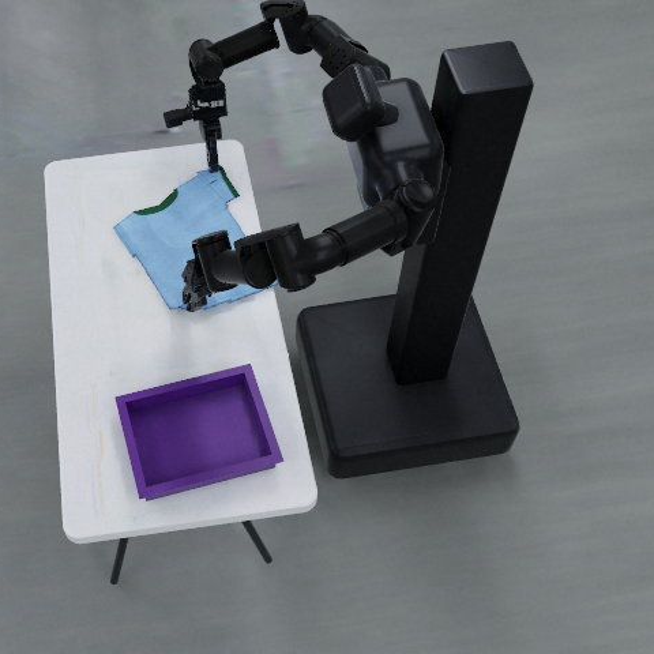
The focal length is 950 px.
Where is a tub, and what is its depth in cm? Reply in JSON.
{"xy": [177, 438], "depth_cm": 231.4}
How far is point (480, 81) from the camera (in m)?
2.001
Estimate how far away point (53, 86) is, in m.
4.146
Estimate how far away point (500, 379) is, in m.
2.977
